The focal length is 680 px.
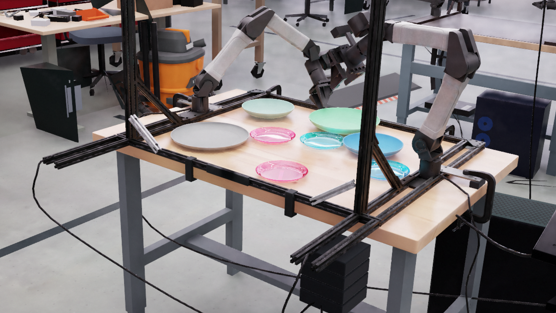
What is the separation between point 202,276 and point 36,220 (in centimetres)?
105.7

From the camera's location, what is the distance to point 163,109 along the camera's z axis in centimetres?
231.4

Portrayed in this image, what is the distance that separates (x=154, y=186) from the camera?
399.9 cm

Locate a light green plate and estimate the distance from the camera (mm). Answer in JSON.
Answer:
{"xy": [261, 111], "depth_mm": 2608}

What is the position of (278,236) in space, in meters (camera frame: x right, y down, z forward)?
(0.001, 0.406, 3.441)

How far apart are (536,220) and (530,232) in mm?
53

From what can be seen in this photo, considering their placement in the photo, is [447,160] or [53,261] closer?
[447,160]

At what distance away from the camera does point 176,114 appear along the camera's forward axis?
2371 millimetres

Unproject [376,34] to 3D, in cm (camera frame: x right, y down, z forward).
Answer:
(23.0, -28.6, 158.8)

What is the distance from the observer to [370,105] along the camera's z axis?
1648mm

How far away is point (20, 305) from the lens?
2820 millimetres

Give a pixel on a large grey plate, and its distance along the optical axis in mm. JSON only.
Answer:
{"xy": [197, 134], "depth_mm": 2339}

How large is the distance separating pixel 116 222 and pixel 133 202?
114.9 centimetres

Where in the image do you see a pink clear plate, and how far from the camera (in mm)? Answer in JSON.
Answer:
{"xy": [291, 168], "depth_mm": 2074}

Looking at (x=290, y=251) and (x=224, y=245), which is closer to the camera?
(x=224, y=245)

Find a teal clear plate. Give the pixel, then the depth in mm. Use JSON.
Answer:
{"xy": [313, 141], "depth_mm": 2311}

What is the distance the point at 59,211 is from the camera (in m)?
3.655

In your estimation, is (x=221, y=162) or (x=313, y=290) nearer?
(x=313, y=290)

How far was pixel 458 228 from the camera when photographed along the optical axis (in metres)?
2.070

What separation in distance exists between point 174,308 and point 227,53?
3.591ft

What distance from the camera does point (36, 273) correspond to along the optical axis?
3.063 metres
